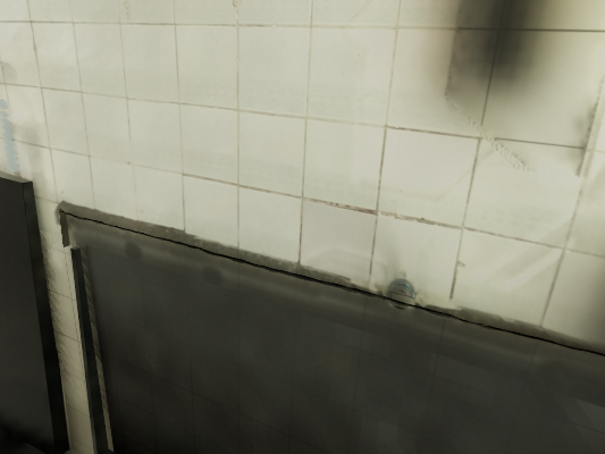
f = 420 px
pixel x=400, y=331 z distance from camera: 0.82m
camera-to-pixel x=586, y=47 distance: 0.56m
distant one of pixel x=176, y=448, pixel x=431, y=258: Pixel x=176, y=448
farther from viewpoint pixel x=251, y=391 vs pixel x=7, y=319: Pixel x=7, y=319
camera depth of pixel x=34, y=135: 1.17m
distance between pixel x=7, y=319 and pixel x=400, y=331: 1.31m
